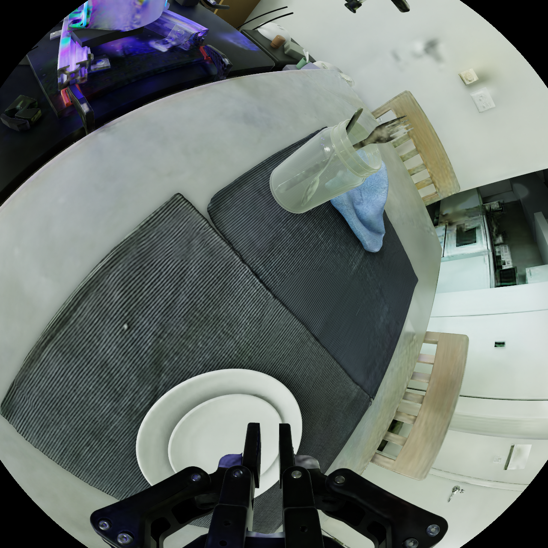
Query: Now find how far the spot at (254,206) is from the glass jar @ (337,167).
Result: 11.3cm.
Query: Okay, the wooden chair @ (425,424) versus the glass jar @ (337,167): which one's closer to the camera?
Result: The glass jar.
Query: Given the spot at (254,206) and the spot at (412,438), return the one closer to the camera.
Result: The spot at (254,206).
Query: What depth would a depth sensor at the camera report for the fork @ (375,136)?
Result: 20.4cm.
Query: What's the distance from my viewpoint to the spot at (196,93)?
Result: 24.2cm.
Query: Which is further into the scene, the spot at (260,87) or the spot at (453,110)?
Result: The spot at (453,110).
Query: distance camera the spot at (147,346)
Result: 18.8cm.
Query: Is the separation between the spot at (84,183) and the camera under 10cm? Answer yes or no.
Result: No.
